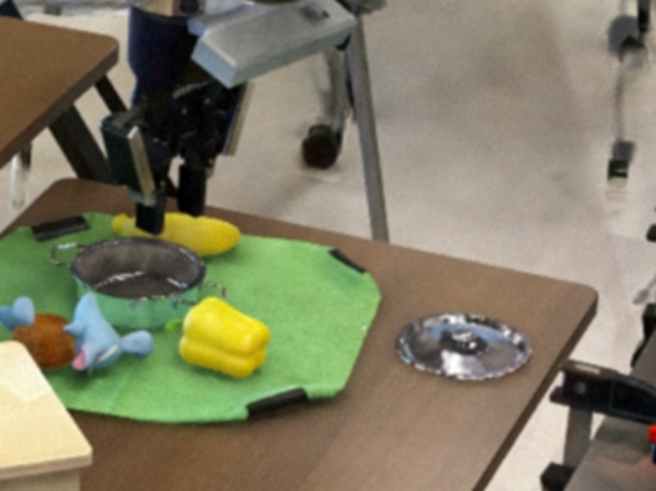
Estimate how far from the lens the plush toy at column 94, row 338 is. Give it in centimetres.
226cm
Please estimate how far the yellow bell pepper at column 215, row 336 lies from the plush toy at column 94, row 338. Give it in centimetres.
9cm
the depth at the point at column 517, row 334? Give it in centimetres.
236cm
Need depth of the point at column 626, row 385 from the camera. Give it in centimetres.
207cm
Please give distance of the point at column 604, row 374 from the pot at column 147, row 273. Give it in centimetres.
46cm
